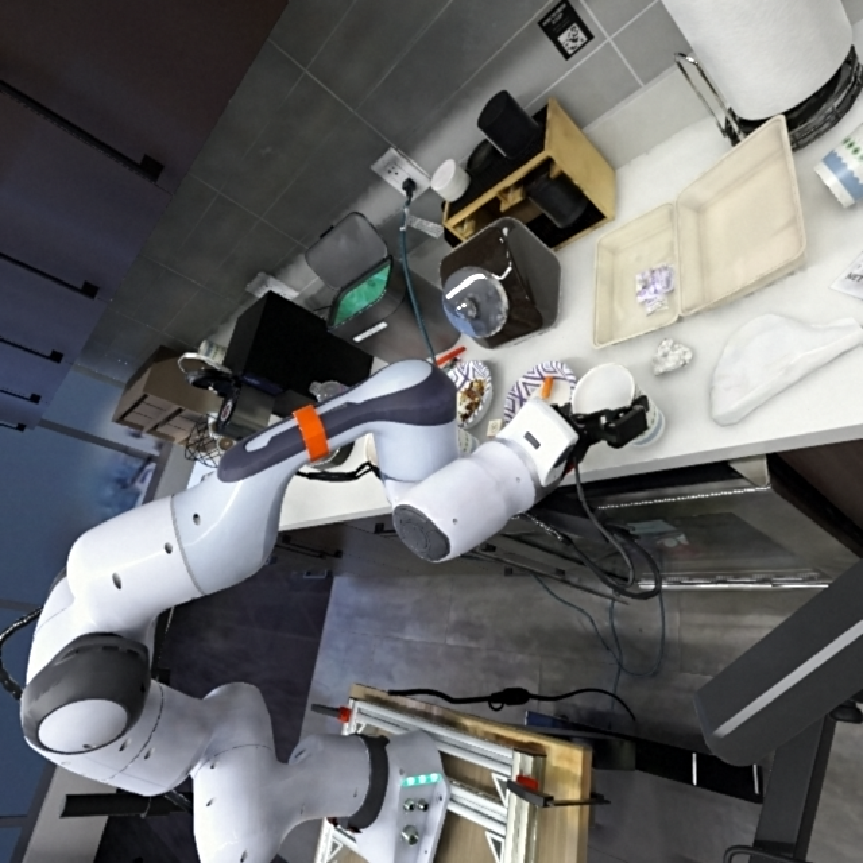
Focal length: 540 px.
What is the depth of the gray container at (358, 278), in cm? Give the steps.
Real size ≈ 33.8 cm
Edges: (341, 220), (384, 362)
Size in pixels = √((384 − 341)² + (362 − 220)²) = 148 px
Distance = focal length × real size / size in pixels = 540 × 33.8 / 148 = 123.3 cm
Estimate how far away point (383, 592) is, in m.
2.47
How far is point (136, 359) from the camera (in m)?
2.11
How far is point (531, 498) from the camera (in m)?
0.57
